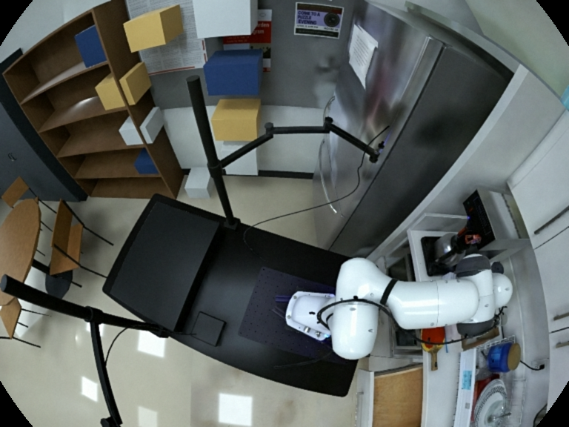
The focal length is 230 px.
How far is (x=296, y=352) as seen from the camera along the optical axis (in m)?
0.76

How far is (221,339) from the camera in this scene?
0.78m

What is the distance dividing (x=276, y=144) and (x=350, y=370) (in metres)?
1.73

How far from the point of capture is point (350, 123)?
998 millimetres

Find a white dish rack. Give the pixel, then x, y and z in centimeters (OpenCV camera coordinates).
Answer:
(465, 388), at (80.9, 78.2, 56.0)

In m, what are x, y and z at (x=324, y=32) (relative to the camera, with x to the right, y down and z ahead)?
(0.236, -1.077, 1.037)

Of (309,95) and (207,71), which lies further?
(309,95)

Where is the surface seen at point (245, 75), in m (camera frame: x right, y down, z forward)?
(-0.210, -0.745, 1.059)

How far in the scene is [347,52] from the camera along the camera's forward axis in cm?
96.7

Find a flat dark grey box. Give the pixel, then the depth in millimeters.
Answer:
(204, 328), 760 millimeters

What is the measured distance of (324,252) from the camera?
3.220 feet

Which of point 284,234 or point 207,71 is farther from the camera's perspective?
point 284,234

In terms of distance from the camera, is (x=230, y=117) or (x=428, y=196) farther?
(x=230, y=117)

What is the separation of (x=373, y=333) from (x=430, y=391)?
28.59 inches

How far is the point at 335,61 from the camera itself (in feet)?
3.96

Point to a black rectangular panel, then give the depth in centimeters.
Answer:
(180, 238), 87.9 centimeters

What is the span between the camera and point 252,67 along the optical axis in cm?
101.6

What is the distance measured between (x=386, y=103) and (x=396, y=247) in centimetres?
92.9

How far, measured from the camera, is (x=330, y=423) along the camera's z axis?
3.823 feet

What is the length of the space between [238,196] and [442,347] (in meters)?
2.00
